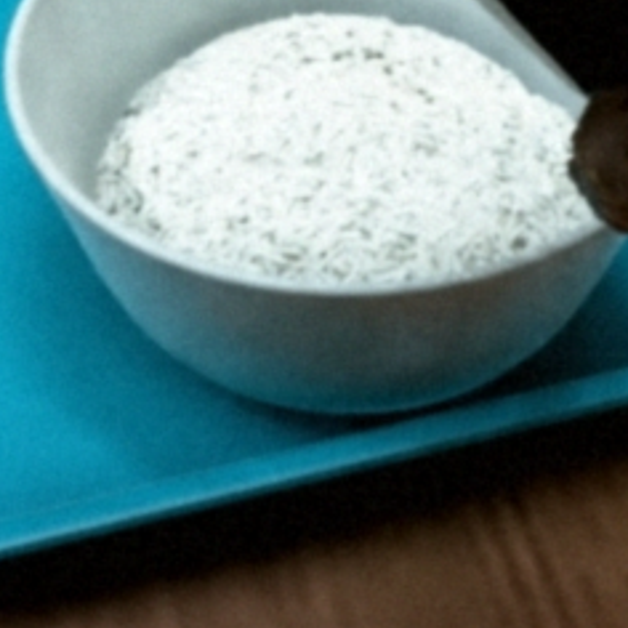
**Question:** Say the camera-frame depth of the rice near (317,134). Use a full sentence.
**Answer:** The range from the camera to the rice near (317,134) is 0.293 m.

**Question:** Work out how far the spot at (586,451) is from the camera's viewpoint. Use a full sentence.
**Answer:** The spot at (586,451) appears at a camera distance of 0.288 m.

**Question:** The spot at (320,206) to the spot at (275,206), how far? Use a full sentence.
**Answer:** Taking depth into account, the spot at (320,206) and the spot at (275,206) are 0.008 m apart.

